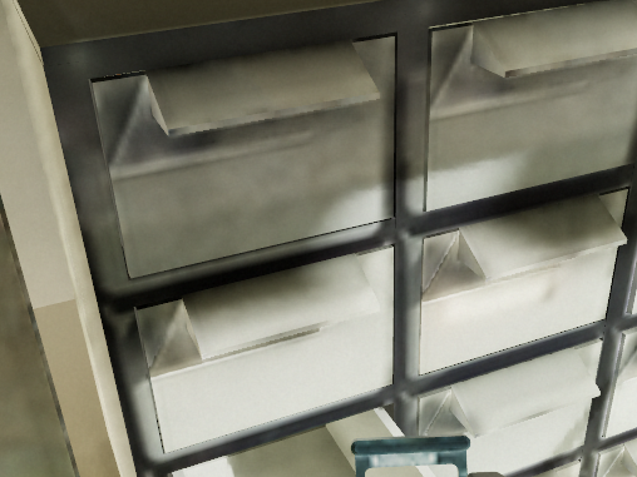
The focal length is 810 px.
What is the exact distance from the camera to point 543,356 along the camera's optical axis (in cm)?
17.2

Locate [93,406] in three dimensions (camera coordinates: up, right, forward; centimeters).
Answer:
(-5.8, -7.8, 27.6)

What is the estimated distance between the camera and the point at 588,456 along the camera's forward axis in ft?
0.637

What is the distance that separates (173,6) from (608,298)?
0.108 m

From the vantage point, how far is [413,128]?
0.134 meters

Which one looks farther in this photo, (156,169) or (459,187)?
(459,187)

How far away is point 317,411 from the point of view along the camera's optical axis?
0.153m

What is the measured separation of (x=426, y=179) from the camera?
139 millimetres

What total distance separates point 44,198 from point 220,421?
20.1cm

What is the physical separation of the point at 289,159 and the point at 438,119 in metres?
0.026

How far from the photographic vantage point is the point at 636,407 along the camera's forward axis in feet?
0.629

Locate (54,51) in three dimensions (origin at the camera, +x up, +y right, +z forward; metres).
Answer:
(0.024, -0.034, 0.108)

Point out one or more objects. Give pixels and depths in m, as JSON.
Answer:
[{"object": "sim card tray", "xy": [431, 453], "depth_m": 0.106}]

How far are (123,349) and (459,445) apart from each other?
2.25 inches

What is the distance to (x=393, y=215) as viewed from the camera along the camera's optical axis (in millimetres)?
140

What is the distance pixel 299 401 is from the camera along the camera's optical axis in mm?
149
